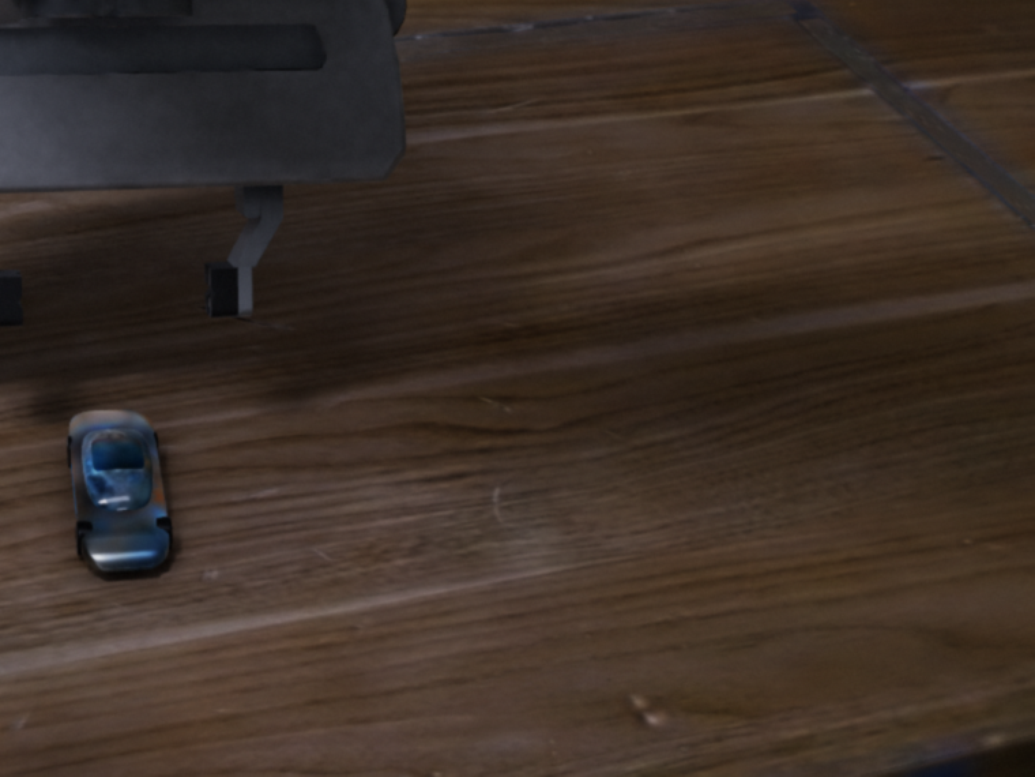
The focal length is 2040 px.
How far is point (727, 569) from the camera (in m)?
0.701
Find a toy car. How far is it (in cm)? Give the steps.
Pixel: (119, 533)
Edge pixels: (73, 495), (163, 485)
Size in pixels = sqrt((163 - 73)^2 + (495 - 485)^2) = 91 px
Physical size ≈ 3.0 cm
Distance from the camera = focal length * physical size / size in pixels = 2040 * 3.0 / 91 = 67.3 cm
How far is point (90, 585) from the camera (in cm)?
66.9
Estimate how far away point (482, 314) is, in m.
0.819
